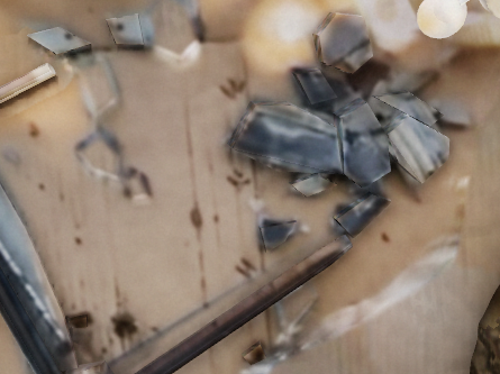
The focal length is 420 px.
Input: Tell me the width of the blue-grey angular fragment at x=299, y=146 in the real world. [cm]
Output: 5.0 centimetres
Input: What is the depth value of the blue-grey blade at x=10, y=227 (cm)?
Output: 32.1 centimetres
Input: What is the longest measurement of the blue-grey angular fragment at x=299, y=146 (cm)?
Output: 8.5 centimetres
